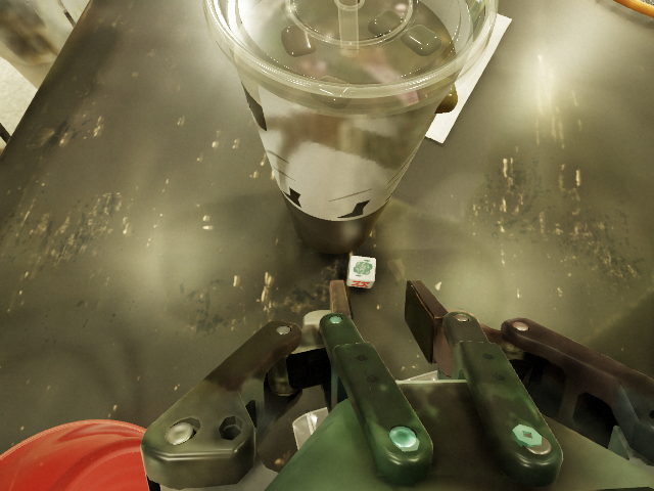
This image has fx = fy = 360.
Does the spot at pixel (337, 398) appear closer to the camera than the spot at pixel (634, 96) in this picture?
yes
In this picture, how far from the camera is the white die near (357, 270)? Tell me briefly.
It's roughly 8.8 inches from the lens.
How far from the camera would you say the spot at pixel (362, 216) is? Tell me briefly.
Depth: 7.2 inches.
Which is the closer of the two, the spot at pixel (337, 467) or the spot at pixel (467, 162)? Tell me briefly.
Should be the spot at pixel (337, 467).
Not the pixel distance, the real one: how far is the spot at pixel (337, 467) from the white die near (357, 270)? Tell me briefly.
They're about 6.1 inches apart.
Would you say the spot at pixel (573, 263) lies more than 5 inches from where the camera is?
yes
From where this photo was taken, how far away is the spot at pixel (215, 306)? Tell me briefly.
About 9.0 inches.
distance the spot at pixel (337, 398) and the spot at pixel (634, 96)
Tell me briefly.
That's roughly 14.7 inches.
